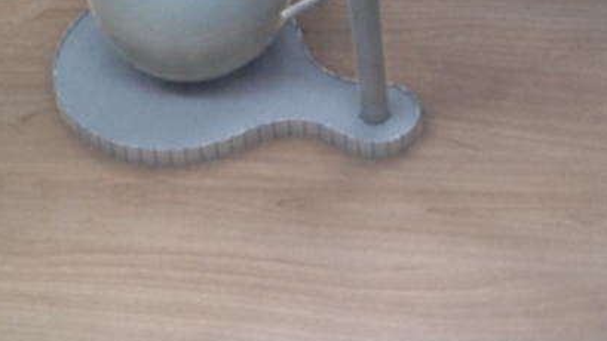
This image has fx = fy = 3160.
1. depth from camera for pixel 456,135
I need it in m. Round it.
Approx. 2.1 m
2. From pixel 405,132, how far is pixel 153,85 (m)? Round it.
Approx. 0.2 m
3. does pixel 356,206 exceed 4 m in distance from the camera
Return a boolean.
False
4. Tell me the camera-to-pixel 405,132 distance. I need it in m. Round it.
Approx. 2.0 m
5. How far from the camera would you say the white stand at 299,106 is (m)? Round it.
Approx. 2.1 m
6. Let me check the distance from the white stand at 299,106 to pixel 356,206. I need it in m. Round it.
Approx. 0.1 m
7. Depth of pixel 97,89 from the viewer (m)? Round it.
Approx. 2.1 m
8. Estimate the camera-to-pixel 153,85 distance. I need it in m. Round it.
Approx. 2.1 m
